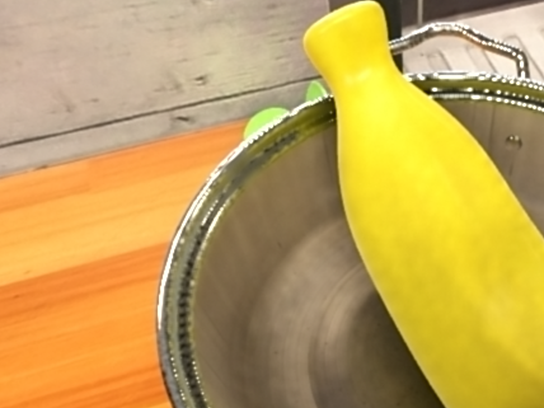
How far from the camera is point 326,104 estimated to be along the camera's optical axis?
0.415ft

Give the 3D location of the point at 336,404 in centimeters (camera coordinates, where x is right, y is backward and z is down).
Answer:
(1.2, -11.4, 3.9)

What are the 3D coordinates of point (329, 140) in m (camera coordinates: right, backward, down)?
(0.013, -0.129, -0.013)

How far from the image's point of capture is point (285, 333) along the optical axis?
0.127 metres

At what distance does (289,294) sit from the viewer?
132 mm

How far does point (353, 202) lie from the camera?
0.109 meters

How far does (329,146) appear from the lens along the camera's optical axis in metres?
0.130

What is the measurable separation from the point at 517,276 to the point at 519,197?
51 millimetres

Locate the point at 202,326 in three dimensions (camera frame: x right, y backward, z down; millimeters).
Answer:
(-11, -106, 21)

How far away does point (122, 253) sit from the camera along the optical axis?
9.01 inches

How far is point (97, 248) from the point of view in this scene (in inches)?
9.14

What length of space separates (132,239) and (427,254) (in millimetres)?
154

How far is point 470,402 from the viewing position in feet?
0.270

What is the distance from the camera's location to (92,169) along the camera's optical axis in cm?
25.7
